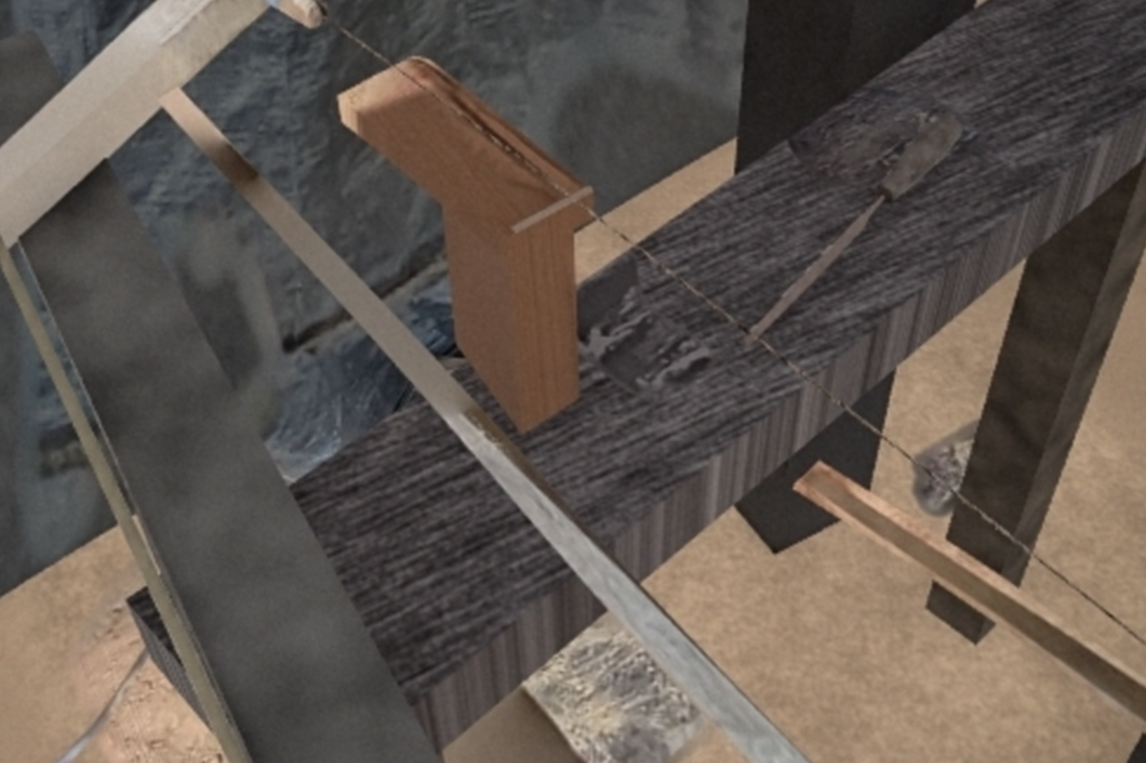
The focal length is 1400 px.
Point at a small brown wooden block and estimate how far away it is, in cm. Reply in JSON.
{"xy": [518, 257], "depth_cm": 69.0}
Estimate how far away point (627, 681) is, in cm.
158.1
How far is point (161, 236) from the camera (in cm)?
139.3
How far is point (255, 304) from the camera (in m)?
1.63
